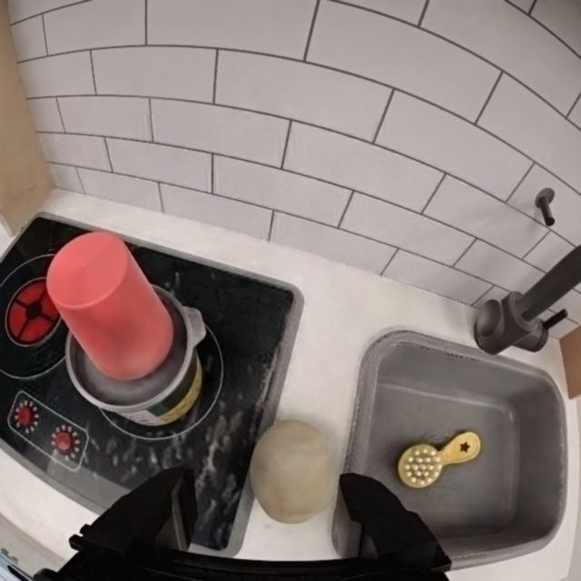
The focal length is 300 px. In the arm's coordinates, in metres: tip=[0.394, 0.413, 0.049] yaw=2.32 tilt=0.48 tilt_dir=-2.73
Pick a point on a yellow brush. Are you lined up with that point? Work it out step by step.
Yellow brush: at (420, 474)
Where the gripper would land: (257, 490)
Error right in the picture ≈ 0.137 m
Error up in the picture ≈ -0.005 m (measured in the arm's xy plane; from this camera angle, the point appears above the landing spot)
Picture right, in the arm's axes = (cos(yaw), sin(yaw)) = (cos(2.32), sin(2.32)) = (-0.681, 0.732)
Picture up, in the arm's axes = (-sin(yaw), cos(yaw)) = (-0.732, -0.681)
Move = error right × picture right + error up × picture up = 0.137 × (-0.681, 0.732) + (-0.005) × (-0.732, -0.681) = (-0.090, 0.104) m
Goal = tip + move = (0.394, 0.413) + (-0.090, 0.104) = (0.304, 0.517) m
Distance to move = √((-0.090)² + 0.104²) = 0.138 m
Lined up (within 0.02 m)? 0.138 ≥ 0.02, so no
